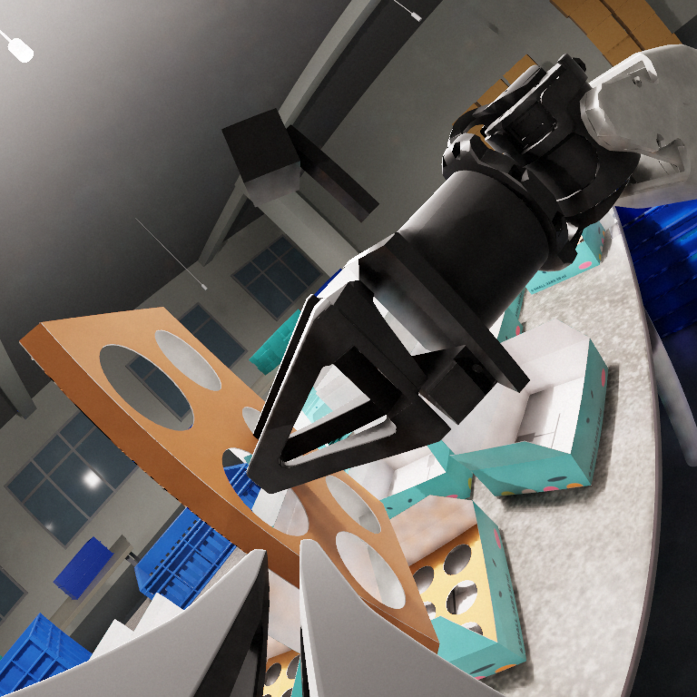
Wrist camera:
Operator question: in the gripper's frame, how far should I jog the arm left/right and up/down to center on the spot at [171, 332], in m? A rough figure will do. left by 0.07, up by 0.03
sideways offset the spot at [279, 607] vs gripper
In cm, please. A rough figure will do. left by 2
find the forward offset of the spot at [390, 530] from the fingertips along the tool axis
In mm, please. 128
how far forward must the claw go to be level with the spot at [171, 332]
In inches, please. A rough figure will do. 5
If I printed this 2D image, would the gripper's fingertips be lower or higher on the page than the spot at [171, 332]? lower
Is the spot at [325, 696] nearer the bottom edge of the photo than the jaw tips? yes
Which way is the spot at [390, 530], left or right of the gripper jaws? right
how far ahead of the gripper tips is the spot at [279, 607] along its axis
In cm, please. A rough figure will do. 21
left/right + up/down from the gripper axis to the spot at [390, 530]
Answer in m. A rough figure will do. right by 0.05, down by 0.08
